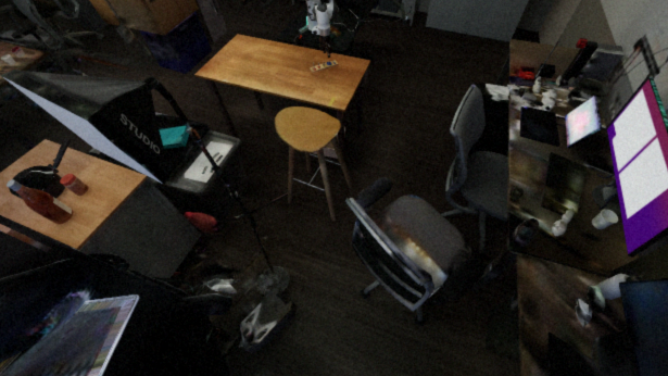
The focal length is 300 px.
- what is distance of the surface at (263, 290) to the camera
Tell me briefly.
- Its depth is about 7.0 ft.
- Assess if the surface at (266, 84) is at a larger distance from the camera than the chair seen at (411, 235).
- yes
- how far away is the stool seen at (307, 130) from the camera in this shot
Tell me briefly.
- Roughly 6.2 ft from the viewpoint.
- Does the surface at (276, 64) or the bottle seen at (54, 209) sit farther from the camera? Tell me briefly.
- The surface at (276, 64) is farther.
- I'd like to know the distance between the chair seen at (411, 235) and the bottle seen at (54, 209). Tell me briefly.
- It comes to 5.5 ft.
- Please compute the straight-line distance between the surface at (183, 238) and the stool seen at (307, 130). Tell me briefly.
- That's roughly 3.5 ft.
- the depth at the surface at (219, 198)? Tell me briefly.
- The camera is 7.6 ft from the surface at (219, 198).
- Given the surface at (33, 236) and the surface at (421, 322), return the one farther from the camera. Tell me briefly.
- I think the surface at (421, 322).
